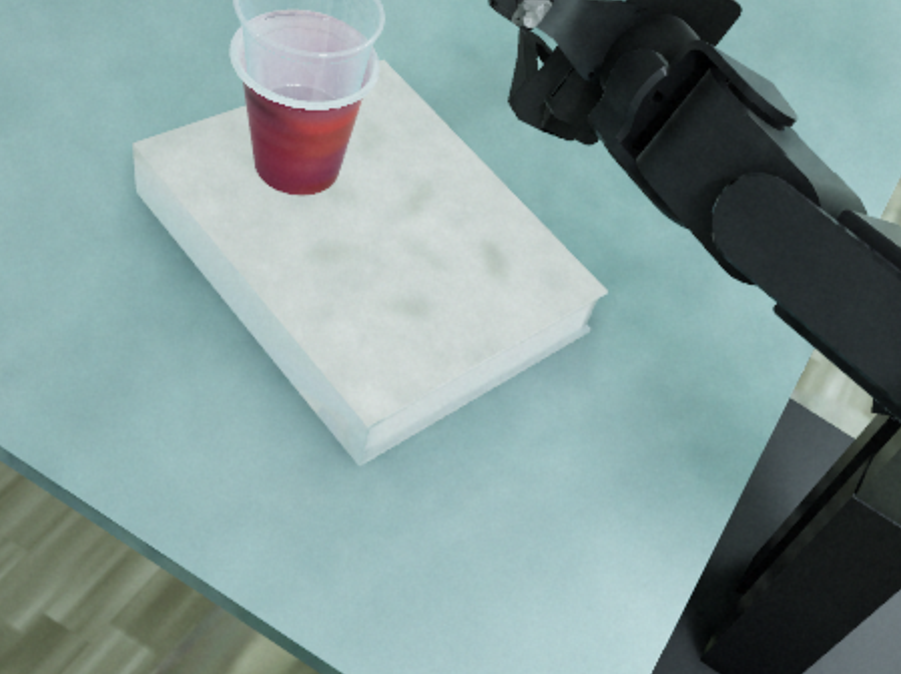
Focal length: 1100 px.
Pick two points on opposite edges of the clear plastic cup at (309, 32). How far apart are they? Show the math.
Real size ≈ 6.5 cm
Edges: (234, 7), (369, 52)
Size in the image = √((369 - 234)² + (52 - 7)²) = 142 px
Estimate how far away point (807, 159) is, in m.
0.514
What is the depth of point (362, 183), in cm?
63.4
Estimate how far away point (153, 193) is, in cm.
61.5
